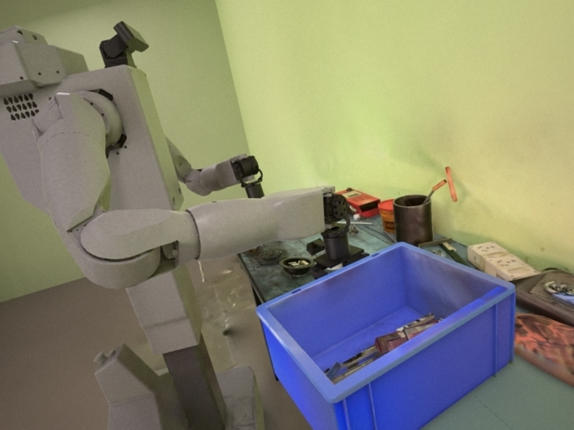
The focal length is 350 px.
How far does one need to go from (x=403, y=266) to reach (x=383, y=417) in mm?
368

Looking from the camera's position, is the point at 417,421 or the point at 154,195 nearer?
the point at 417,421

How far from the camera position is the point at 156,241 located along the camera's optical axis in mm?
541

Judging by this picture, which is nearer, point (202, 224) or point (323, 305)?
point (202, 224)

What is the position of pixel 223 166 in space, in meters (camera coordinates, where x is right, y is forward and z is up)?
(-0.221, 1.224, 0.172)

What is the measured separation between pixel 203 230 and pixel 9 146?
0.699 metres

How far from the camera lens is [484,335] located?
57.6cm

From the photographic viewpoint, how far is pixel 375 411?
0.491 metres

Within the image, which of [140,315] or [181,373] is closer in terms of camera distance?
[140,315]

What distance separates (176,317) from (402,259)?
74.3 cm

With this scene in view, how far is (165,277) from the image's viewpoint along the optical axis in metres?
1.084

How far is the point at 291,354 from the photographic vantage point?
1.740ft

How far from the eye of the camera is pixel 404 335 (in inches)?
26.47

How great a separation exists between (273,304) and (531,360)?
47.2 cm

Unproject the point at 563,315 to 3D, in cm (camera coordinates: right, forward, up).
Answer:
(53.7, 67.9, -19.6)

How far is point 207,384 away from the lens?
50.03 inches

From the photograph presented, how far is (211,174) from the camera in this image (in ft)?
4.342
